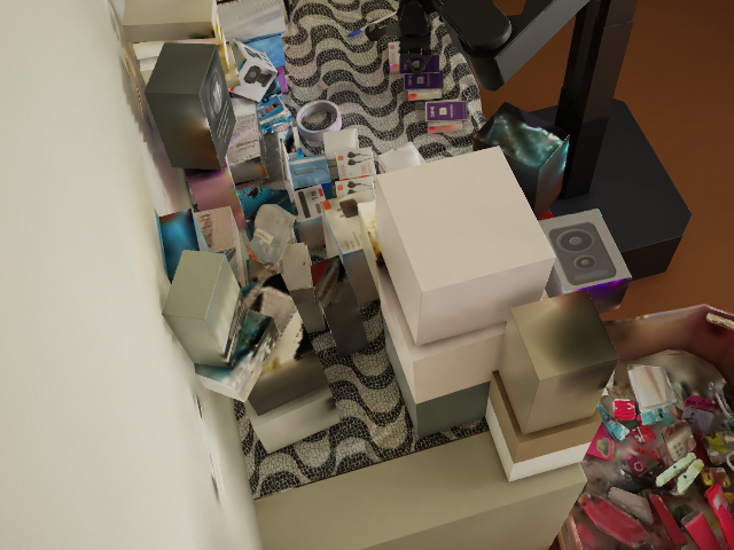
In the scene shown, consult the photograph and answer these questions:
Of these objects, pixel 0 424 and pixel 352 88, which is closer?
pixel 0 424

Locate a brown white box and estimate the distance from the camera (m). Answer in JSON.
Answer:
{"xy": [561, 437], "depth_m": 1.203}

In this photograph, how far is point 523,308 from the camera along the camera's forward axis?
1.064 m

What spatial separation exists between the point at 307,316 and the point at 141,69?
52.4cm

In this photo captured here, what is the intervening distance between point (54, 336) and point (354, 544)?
0.856 metres

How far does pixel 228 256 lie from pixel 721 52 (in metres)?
2.500

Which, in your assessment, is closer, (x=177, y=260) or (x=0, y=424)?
(x=0, y=424)

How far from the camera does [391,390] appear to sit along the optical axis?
1449 millimetres

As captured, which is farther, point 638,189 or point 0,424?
point 638,189

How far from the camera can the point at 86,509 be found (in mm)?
554

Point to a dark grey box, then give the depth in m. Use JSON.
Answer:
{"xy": [192, 84], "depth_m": 1.217}

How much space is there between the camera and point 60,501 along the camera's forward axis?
51.1 centimetres

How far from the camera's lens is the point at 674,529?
1843mm

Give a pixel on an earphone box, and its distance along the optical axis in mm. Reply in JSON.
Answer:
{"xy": [353, 158], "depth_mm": 1605}

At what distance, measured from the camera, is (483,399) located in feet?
4.373

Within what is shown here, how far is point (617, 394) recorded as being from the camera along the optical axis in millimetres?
2097

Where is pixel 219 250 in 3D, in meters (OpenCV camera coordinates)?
(-0.248, -0.042, 1.328)

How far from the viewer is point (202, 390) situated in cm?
116.8

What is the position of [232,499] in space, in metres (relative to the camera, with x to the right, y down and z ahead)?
(-0.198, 0.330, 1.159)

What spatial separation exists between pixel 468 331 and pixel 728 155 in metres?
2.073
